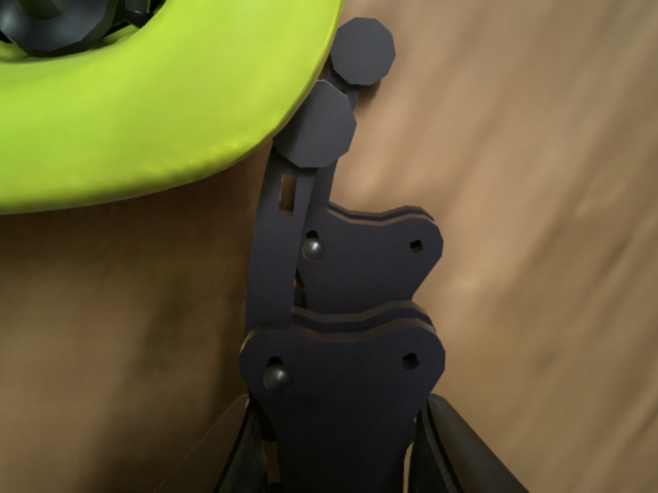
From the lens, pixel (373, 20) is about 9.8 centimeters away.
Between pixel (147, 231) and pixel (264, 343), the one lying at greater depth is pixel (147, 231).
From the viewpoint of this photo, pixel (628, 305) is 12.2 centimeters away.
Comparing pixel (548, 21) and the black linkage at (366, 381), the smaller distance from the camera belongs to the black linkage at (366, 381).
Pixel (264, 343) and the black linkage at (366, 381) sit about 1.5 centimeters from each other.
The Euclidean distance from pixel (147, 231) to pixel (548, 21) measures 8.5 centimeters.
